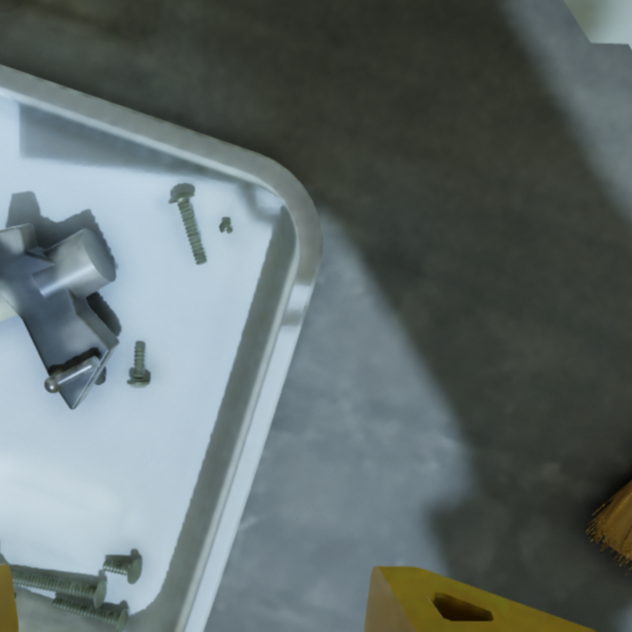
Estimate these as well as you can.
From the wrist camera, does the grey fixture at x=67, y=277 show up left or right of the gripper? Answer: left
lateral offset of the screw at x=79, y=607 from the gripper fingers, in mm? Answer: left 40
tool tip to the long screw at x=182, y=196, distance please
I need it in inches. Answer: 5.2
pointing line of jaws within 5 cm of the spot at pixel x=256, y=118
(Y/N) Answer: Y
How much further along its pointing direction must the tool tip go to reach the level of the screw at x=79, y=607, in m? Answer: 0.105
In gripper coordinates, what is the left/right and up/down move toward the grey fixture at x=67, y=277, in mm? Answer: left 36; down 13
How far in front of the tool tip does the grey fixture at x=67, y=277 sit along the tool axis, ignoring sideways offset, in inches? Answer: 4.8
